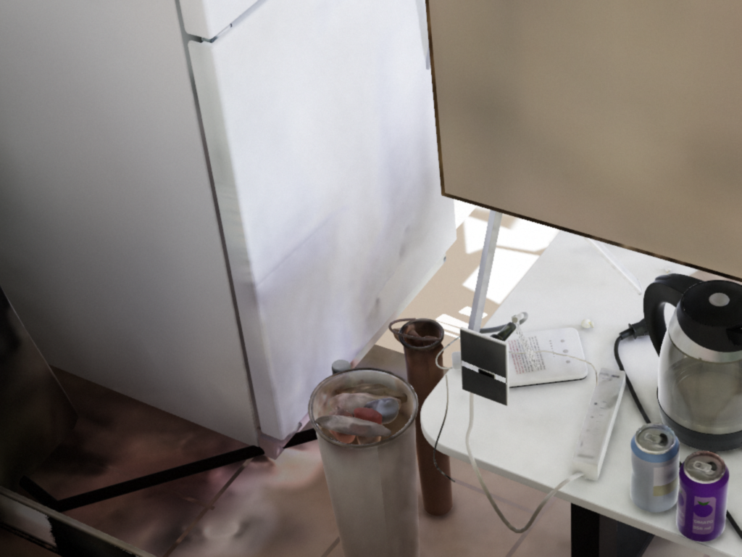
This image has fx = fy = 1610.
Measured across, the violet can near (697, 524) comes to 0.06 meters.
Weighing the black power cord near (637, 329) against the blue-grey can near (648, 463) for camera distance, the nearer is the blue-grey can.
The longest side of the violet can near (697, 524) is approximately 0.13 meters.
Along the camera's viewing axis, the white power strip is 2.31 meters out.
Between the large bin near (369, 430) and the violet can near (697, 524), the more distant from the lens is the large bin.
